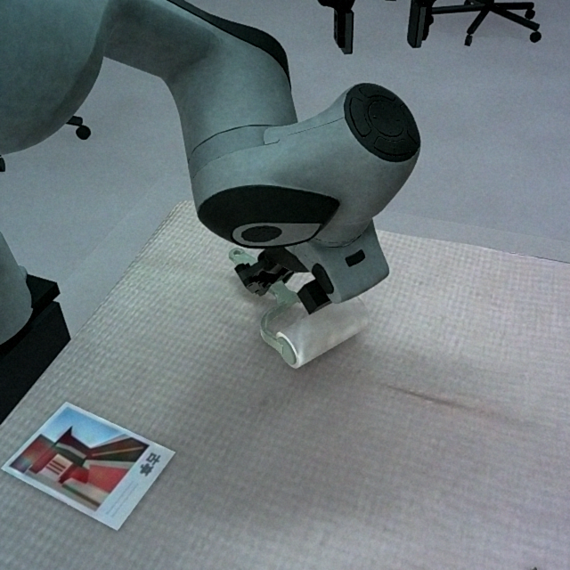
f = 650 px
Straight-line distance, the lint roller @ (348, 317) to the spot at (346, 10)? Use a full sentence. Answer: The estimated distance from the spot at (346, 10) to the lint roller @ (348, 317) is 12.4 in.
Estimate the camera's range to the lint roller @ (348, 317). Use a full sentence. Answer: The z-distance from the camera to the lint roller @ (348, 317) is 28.1 in.
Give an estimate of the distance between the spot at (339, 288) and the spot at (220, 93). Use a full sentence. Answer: The direct distance between the spot at (339, 288) and the spot at (220, 93) works out to 8.1 in.
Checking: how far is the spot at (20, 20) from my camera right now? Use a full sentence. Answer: From the lens, the spot at (20, 20) is about 11.7 in away.
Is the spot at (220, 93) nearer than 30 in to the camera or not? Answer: Yep.
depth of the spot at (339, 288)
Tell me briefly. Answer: The depth at the spot at (339, 288) is 23.4 in.
